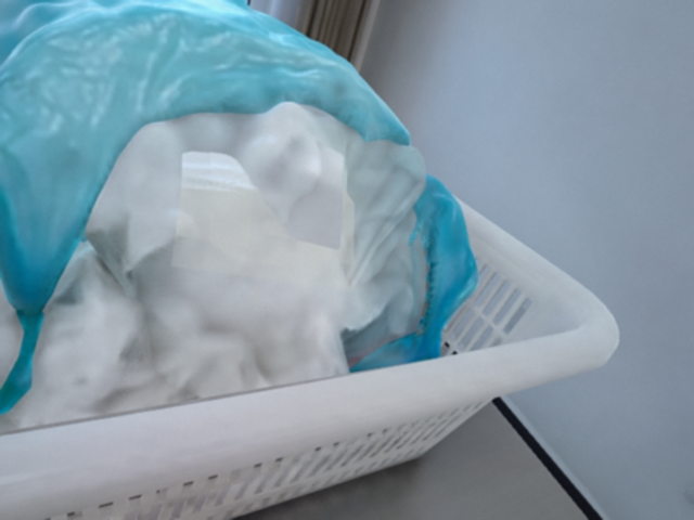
### Estimate how far from the lens the translucent plastic bag at (236, 236) is.
A. 0.520 m B. 0.305 m C. 0.887 m D. 0.178 m
D

### From this vantage point, how far off is the white basket at (225, 442)?
A. 0.027 m B. 0.056 m C. 0.013 m D. 0.116 m
D

### Given 0.11 m, is the spot at pixel (390, 473) nearer the camera than that?
A. No B. Yes
A

